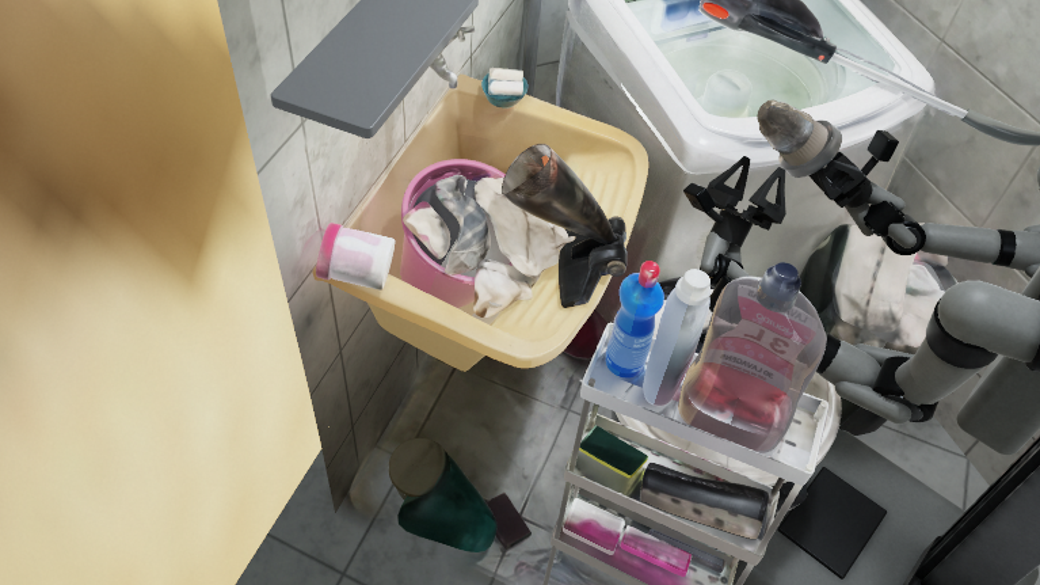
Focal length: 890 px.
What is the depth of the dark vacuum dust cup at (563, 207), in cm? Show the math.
Actual size ≈ 25.9 cm
Endpoints: (531, 146), (600, 277)
Size in the image = √((600 - 531)² + (277 - 146)²) = 148 px
Depth = focal length × actual size / size in the image = 890 × 25.9 / 148 = 155.8 cm
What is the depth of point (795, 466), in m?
1.292
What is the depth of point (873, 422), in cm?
217.8
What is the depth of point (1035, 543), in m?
1.464
